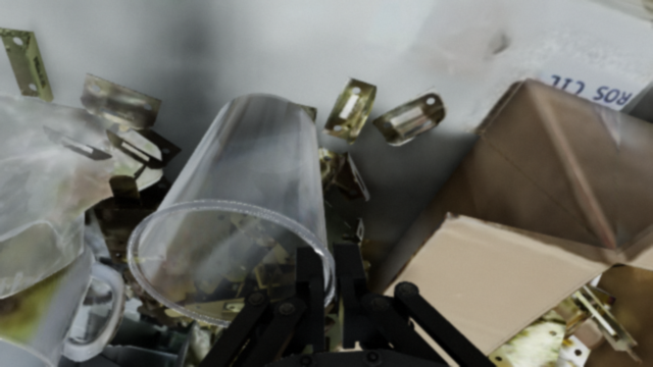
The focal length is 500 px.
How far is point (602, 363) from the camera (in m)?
0.323
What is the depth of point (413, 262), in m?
0.190
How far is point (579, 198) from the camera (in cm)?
20.4
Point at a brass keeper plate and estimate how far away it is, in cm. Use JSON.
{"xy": [31, 65], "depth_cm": 24.9}
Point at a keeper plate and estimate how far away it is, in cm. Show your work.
Pixel: (105, 97)
Edges: (112, 121), (124, 86)
Apparent size = sqrt((124 - 112)^2 + (121 - 86)^2) = 37 px
True size ≈ 2.0 cm
Depth = focal length * true size / apparent size = 500 * 2.0 / 37 = 27.0 cm
